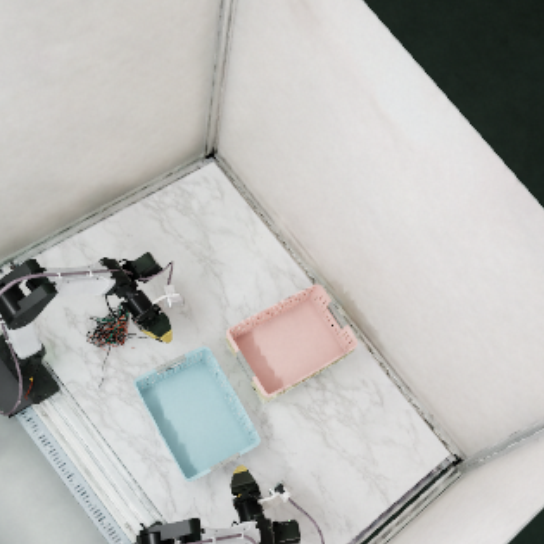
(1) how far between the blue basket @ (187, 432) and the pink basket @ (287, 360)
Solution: 0.32 m
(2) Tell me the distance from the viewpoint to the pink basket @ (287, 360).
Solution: 2.11 m
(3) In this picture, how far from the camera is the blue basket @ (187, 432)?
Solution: 2.03 m
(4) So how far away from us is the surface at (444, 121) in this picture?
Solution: 1.43 m
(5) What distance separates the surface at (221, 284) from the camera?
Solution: 2.22 m
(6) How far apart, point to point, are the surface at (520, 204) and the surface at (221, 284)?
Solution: 1.05 m
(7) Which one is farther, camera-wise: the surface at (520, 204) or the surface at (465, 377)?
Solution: The surface at (465, 377)
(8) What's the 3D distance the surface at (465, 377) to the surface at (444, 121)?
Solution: 0.72 m
